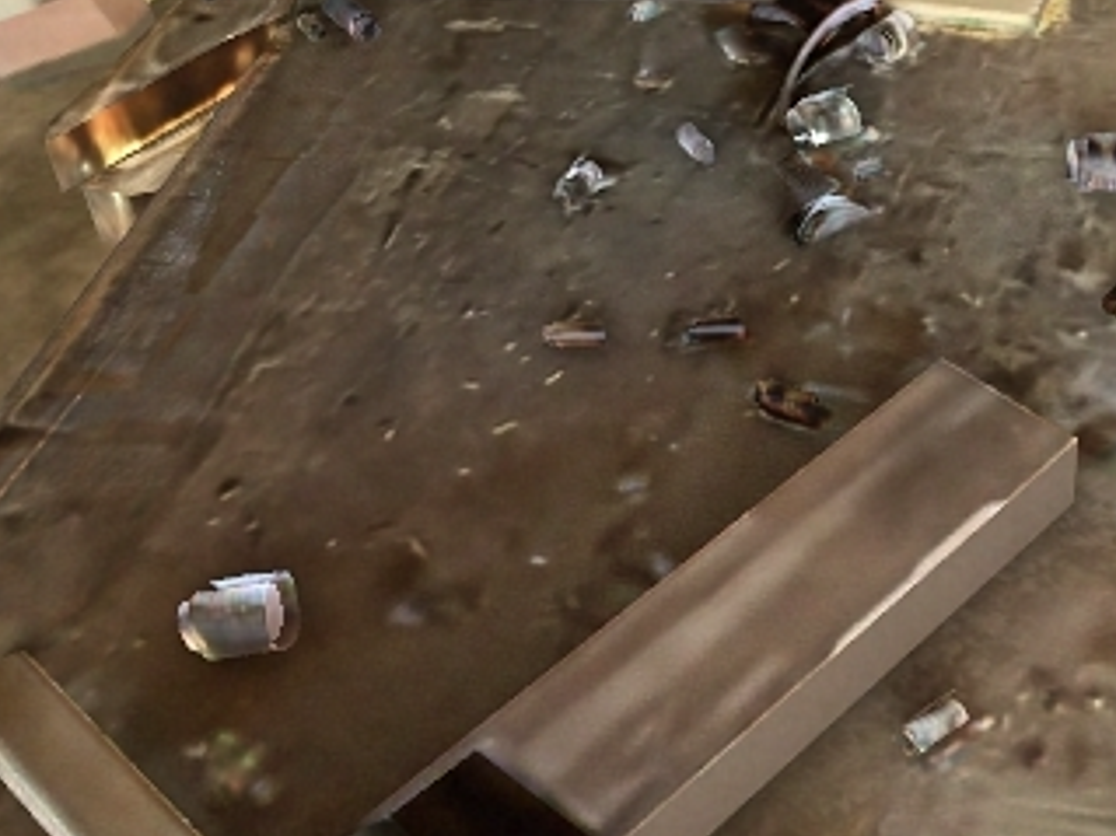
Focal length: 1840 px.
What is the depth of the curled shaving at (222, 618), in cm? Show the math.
Actual size: about 3.8 cm
Edges: (179, 626), (297, 606)
Size in the image = sqrt((297 - 179)^2 + (626 - 606)^2) = 120 px
Distance from the camera = focal length * actual size / size in the image = 1840 * 3.8 / 120 = 58.3 cm
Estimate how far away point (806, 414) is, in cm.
66.8
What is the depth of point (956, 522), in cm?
59.0
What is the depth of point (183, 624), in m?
0.597
